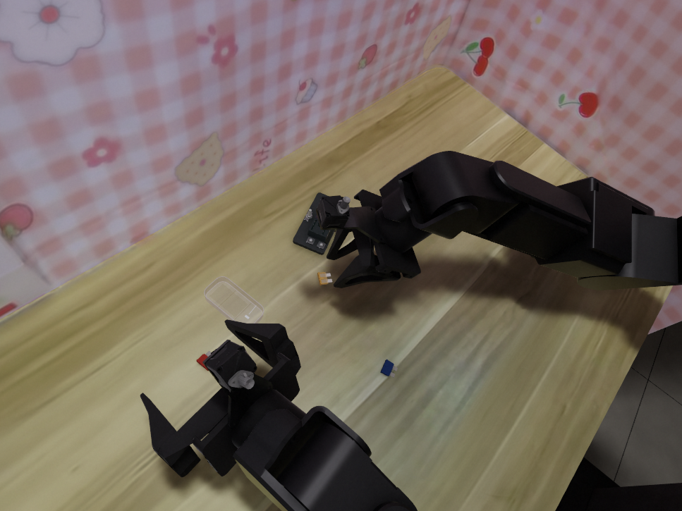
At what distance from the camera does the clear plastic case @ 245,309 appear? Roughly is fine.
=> About 55 cm
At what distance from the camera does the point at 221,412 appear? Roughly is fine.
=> About 36 cm
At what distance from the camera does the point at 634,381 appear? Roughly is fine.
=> About 147 cm
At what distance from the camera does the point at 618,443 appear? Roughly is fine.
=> About 135 cm
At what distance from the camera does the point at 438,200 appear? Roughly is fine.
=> About 42 cm
